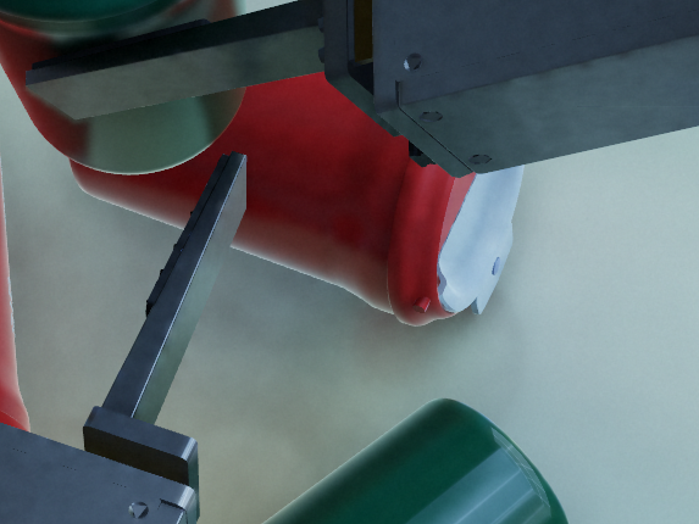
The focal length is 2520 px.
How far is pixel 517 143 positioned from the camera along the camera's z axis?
58.8 cm

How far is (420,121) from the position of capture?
57.6cm

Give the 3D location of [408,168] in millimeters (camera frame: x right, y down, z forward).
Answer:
(18, -29, 775)

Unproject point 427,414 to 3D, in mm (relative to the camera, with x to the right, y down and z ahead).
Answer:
(24, 47, 781)

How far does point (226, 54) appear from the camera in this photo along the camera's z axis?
61.6cm

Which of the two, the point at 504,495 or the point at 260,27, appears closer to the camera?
the point at 260,27

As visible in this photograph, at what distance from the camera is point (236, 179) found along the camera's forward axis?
0.651m

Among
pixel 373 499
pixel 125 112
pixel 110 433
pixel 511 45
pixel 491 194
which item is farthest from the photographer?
pixel 491 194

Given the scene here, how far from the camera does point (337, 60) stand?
0.585 meters

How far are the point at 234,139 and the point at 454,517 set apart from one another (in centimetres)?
14.2

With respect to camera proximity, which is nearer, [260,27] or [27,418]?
[260,27]

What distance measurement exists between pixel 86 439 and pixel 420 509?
0.175m

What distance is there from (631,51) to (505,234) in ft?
0.988

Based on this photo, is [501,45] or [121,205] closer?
[501,45]

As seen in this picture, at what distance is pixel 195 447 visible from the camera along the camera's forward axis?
0.596 meters

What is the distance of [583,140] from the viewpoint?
0.587 m

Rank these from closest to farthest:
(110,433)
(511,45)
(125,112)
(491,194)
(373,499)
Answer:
(511,45)
(110,433)
(125,112)
(373,499)
(491,194)

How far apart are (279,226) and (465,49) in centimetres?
24.5

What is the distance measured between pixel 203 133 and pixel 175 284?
9.3 cm

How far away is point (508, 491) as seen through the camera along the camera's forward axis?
2.493 ft

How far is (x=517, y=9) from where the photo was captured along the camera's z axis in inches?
22.14

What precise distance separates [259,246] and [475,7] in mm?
261

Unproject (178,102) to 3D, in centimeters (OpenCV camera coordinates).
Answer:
(-4.6, -4.3, 68.3)
